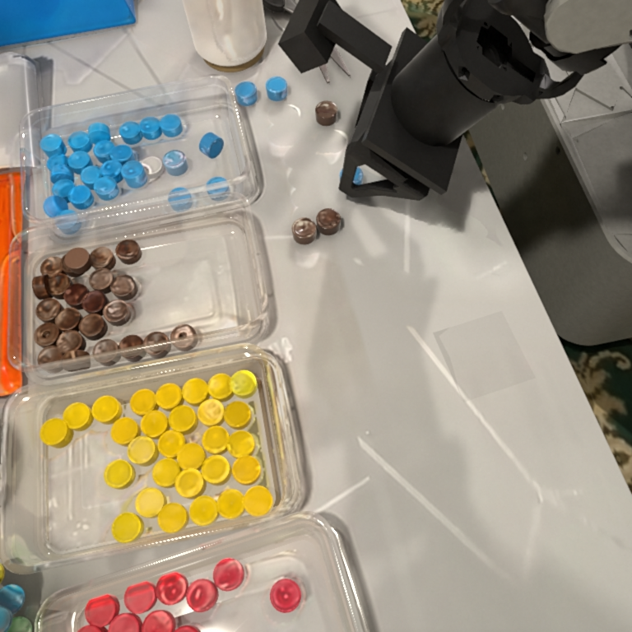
Input: How far off is the brown chocolate at x=113, y=315 from the short yellow cylinder at x=170, y=391?
Output: Approx. 0.078 m.
Input: Does the camera see the brown chocolate at x=113, y=315 from a shorter distance than the spot at pixel x=573, y=318? True or false?
Output: True.
Input: Find the distance between the spot at pixel x=371, y=146 and the camera.
Output: Approx. 0.369 m.
